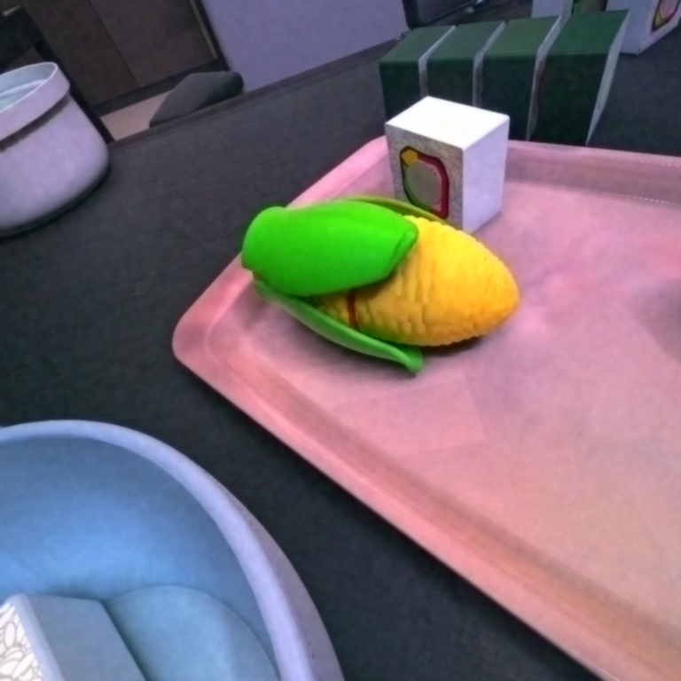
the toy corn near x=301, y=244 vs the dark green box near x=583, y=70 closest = toy corn
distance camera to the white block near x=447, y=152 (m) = 0.125
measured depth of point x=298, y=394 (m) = 0.124
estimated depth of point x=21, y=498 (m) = 0.085
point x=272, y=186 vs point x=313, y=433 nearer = point x=313, y=433
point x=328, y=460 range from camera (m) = 0.098
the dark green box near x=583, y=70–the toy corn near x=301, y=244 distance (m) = 0.131
